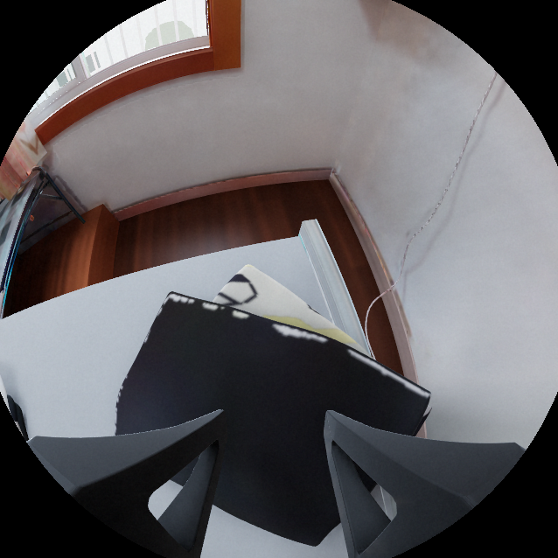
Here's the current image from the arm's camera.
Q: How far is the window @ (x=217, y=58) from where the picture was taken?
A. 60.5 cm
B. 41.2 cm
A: B
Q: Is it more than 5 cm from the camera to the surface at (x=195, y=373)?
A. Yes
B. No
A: A
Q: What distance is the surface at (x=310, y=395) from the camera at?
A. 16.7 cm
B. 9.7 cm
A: B
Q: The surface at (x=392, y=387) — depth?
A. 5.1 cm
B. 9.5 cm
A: B
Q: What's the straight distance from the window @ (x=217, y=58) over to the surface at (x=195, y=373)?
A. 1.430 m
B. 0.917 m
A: B
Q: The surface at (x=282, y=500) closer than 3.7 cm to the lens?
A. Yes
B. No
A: B
